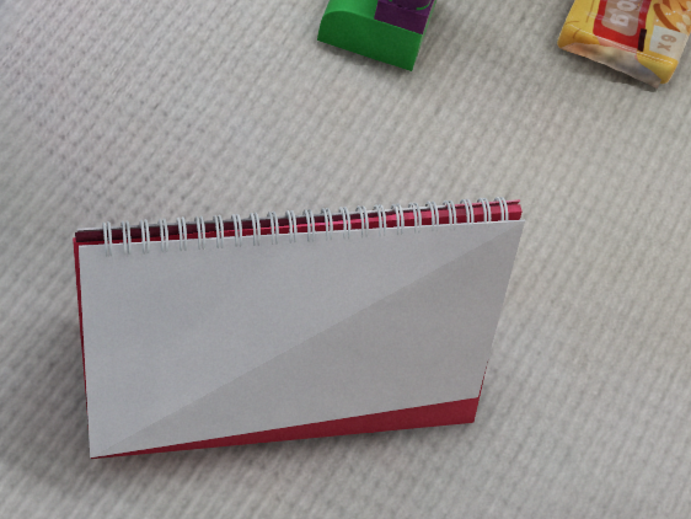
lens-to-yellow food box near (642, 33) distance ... 99.8cm.
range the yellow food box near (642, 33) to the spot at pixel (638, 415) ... 25.4cm.
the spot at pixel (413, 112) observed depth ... 97.4cm.
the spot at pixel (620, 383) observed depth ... 90.1cm.
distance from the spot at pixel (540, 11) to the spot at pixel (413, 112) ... 12.1cm.
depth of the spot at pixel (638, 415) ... 89.2cm.
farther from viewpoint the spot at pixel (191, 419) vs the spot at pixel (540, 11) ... The spot at pixel (540, 11).
